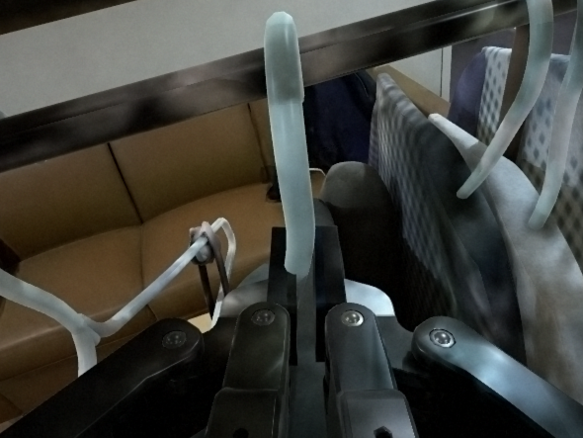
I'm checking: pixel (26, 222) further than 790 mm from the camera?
Yes.
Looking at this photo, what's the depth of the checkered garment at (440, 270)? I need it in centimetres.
Roughly 28 cm from the viewpoint.
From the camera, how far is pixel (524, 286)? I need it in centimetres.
Pixel (524, 286) sits about 21 cm away.
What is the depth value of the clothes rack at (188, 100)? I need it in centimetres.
Roughly 15 cm.
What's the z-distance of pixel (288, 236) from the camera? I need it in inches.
Maybe 4 in.
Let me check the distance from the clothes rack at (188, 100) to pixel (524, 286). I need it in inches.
About 7 in apart.
